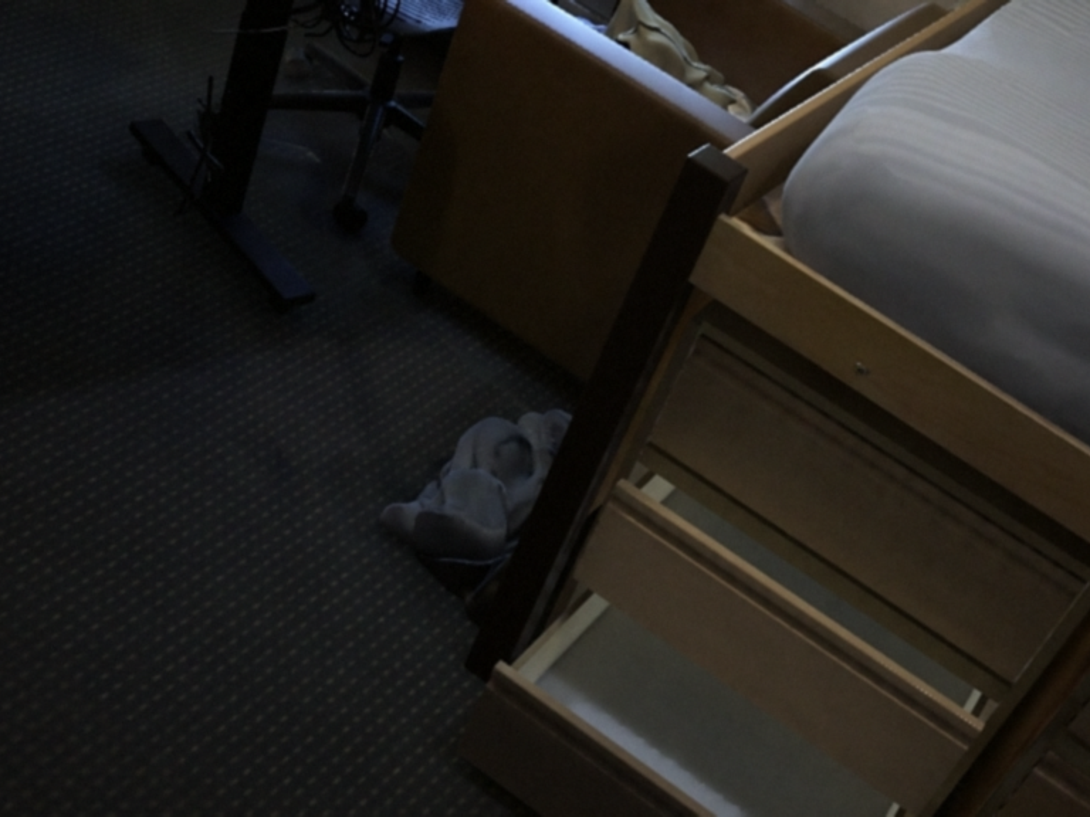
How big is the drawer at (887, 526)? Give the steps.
Real size ≈ 60.8 cm
Edges: (673, 388), (1050, 632)
Size in the image = √((1050 - 673)² + (632 - 388)²) = 449 px
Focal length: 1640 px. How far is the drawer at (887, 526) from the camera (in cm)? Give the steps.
Distance from the camera = focal length · real size / size in the image = 1640 · 60.8 / 449 = 222.1 cm
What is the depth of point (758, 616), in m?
2.326
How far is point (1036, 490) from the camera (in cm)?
201.5
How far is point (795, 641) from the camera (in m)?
2.312
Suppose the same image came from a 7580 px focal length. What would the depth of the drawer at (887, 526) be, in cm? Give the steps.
Distance from the camera = focal length · real size / size in the image = 7580 · 60.8 / 449 = 1026.4 cm
